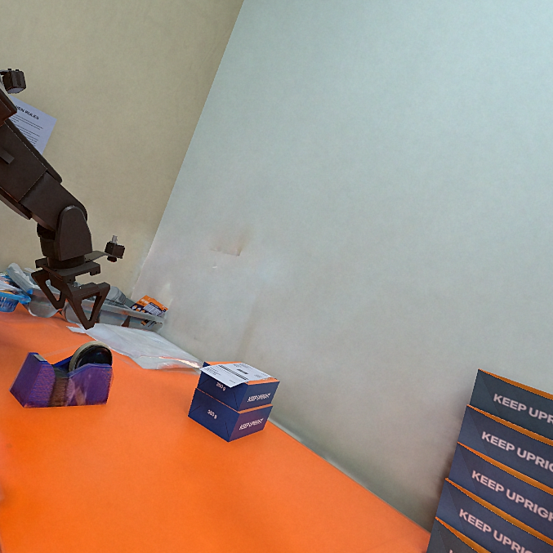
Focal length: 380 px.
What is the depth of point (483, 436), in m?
0.589
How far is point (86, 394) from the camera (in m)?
0.689
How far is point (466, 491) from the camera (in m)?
0.584
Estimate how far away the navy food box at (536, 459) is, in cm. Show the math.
Actual span ≈ 6.1 cm
Edges: (529, 477), (546, 437)
Apparent span = √((546 - 529)² + (477 - 437)²) = 43 px
Distance = focal length · actual span / apparent span = 380 · 6.1 / 43 = 53.9 cm
